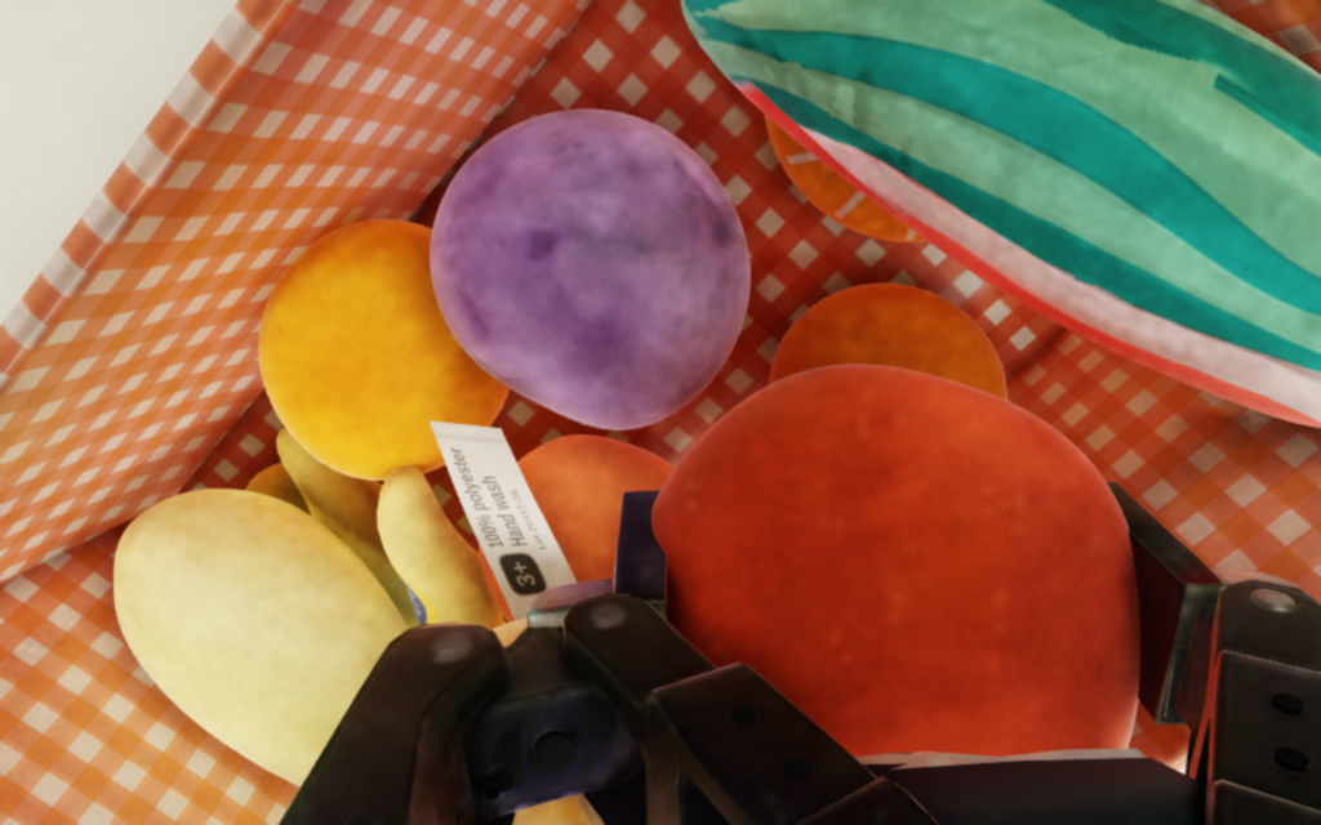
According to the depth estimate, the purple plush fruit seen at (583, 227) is sixteen centimetres from the camera.
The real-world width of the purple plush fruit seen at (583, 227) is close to six centimetres.
